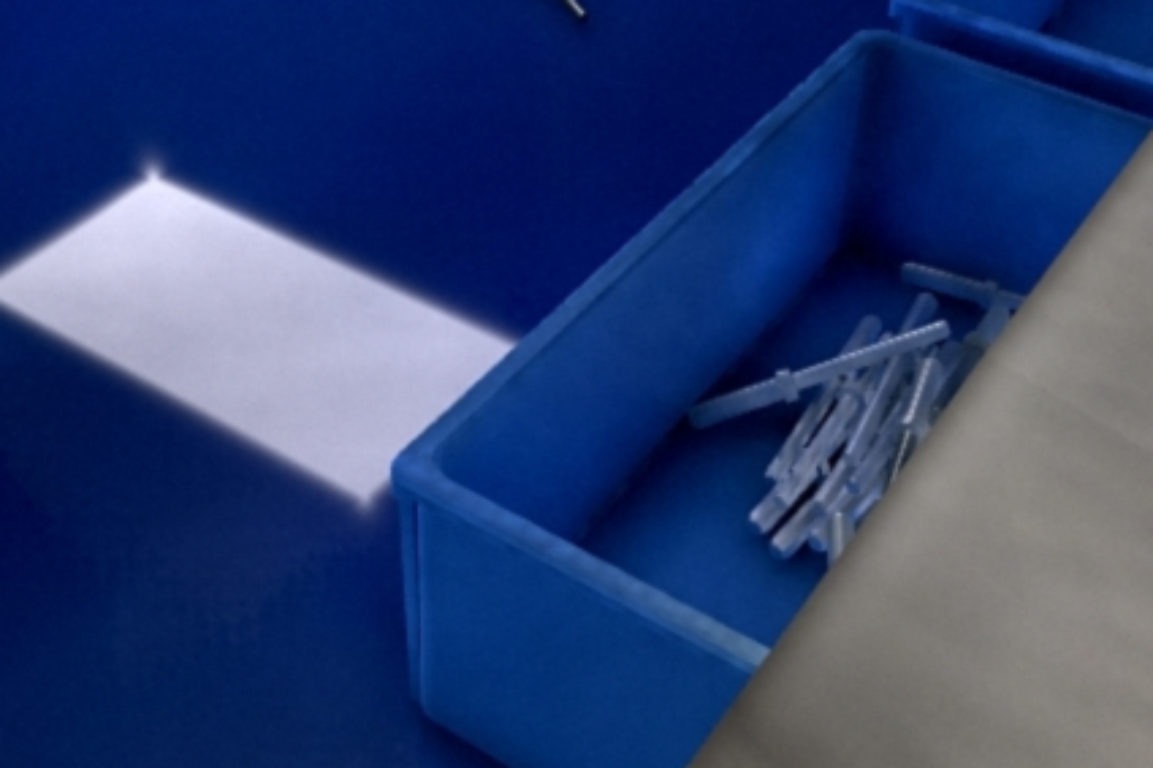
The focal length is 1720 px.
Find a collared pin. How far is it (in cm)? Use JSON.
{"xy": [744, 400], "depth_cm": 30.0}
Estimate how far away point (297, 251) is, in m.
0.349
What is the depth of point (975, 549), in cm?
12.0
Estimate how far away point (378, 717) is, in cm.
25.8
